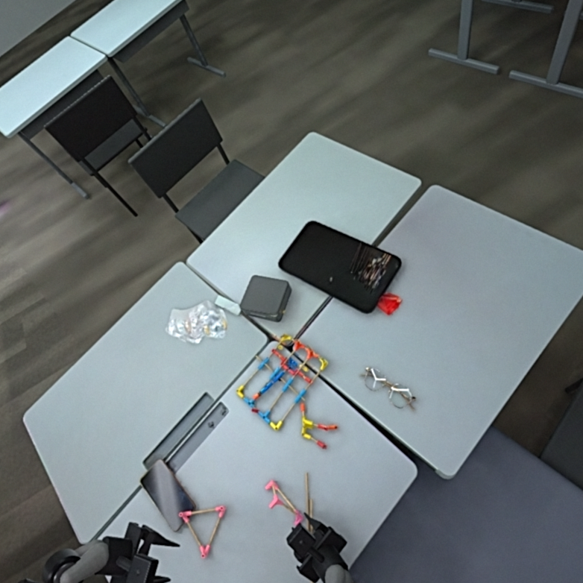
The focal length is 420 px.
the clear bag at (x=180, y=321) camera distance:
1.34 m
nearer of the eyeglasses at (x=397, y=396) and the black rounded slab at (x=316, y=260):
the eyeglasses
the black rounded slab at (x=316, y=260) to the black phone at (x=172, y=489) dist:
0.73 m
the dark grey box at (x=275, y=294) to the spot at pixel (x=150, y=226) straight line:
1.47 m
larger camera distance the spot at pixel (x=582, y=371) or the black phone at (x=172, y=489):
the spot at pixel (x=582, y=371)
